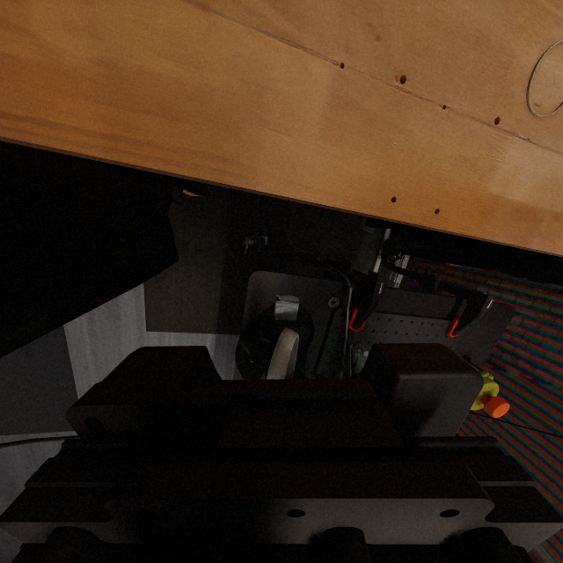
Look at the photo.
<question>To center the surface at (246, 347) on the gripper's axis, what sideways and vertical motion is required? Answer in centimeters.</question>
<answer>In the end effector's frame, pointing the fingers straight at the surface at (246, 347) calls for a shift of 5.6 centimeters left and 6.6 centimeters down.</answer>
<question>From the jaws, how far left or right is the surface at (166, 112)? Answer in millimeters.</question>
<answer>Looks like 124 millimeters left.</answer>
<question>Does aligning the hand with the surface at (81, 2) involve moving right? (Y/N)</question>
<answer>N</answer>
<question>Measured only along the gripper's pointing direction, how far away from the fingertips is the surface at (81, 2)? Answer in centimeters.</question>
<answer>Something like 12.9 centimeters.</answer>
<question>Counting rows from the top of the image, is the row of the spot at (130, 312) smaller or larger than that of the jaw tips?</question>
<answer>The row number is smaller for the spot at (130, 312).</answer>
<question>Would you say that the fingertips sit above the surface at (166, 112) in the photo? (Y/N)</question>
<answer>N.</answer>
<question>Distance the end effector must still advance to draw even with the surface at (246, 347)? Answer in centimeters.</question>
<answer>The surface at (246, 347) is 10.3 centimeters ahead.</answer>
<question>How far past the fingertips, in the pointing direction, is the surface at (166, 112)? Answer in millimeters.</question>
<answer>Around 134 millimeters to go.</answer>
